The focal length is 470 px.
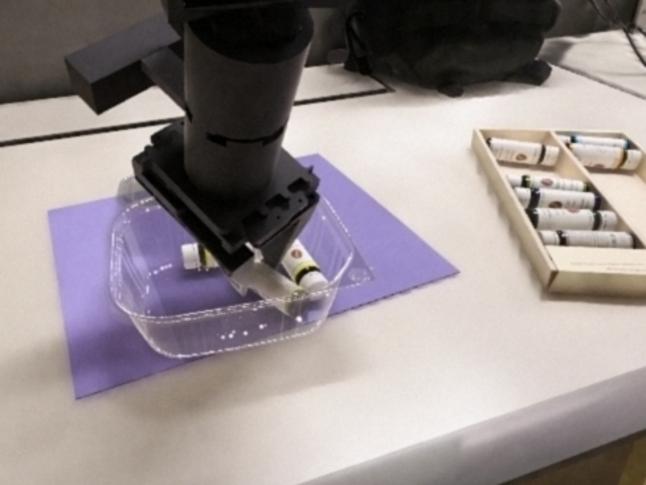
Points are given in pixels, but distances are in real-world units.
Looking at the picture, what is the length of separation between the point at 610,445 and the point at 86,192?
529 mm

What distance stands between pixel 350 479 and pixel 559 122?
629 mm

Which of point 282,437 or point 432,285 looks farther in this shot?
point 432,285

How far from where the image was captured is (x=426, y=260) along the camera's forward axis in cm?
44.0

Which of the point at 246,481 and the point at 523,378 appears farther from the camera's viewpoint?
the point at 523,378

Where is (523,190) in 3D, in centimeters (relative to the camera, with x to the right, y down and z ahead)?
(19.9, -5.0, 50.8)

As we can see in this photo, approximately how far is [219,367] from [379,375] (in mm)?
115

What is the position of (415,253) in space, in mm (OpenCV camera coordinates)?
(83, 12, 448)

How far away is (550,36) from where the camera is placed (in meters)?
1.11

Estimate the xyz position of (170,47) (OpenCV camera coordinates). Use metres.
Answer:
(-0.096, -0.120, 0.292)

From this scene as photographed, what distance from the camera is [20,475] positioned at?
250 mm

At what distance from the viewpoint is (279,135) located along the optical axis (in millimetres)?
256

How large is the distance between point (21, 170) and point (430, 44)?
24.56 inches

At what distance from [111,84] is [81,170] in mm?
326

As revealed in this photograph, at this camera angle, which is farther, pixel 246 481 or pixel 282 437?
pixel 282 437

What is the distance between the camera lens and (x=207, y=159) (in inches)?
10.08

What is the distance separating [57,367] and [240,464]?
156mm

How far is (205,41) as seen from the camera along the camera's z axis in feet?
0.65

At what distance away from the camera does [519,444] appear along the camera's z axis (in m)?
0.30

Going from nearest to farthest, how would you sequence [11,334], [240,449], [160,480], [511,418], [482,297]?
[160,480] < [240,449] < [511,418] < [11,334] < [482,297]

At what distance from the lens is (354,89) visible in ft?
2.65

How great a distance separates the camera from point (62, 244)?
42.7cm

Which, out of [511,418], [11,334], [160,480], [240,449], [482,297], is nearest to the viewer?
[160,480]
